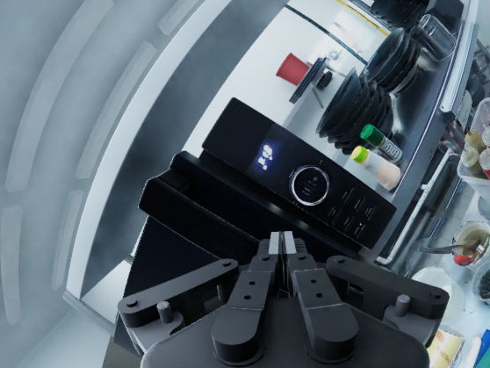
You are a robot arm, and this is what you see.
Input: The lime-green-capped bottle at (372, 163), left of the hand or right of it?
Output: Right for the lime-green-capped bottle at (372, 163).
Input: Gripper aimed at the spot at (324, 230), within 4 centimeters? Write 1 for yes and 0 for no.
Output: 0
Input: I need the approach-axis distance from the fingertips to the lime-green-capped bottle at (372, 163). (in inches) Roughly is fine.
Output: About 8 inches, forward only.
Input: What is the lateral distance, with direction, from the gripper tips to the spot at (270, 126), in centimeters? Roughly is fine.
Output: It comes to 1 centimeter to the left.
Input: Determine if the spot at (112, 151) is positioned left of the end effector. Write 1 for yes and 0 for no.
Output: 1
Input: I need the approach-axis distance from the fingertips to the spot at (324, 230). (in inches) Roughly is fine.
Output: 6 inches in the pointing direction.
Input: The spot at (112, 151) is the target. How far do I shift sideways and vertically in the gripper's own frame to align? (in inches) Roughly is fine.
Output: You'd move 10 inches to the left and 3 inches up.
